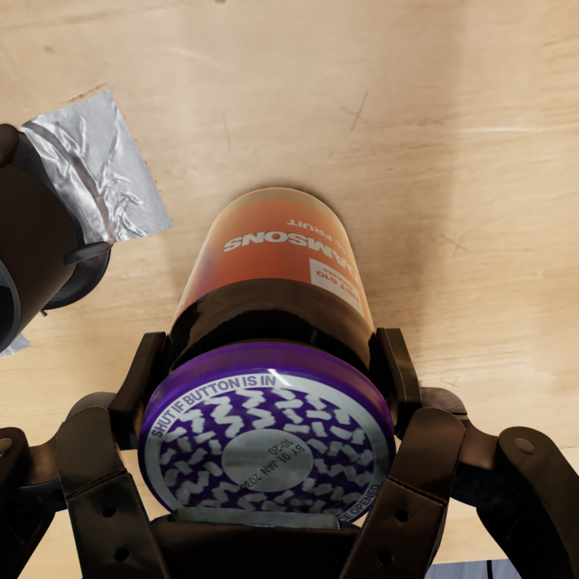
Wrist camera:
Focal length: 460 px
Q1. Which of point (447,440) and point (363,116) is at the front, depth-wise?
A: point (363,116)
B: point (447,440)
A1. B

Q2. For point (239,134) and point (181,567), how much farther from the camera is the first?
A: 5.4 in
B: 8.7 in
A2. A

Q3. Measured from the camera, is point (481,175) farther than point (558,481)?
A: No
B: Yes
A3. B

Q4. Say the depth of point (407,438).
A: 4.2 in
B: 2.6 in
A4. A

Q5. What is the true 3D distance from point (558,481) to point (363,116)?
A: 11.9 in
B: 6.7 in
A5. B

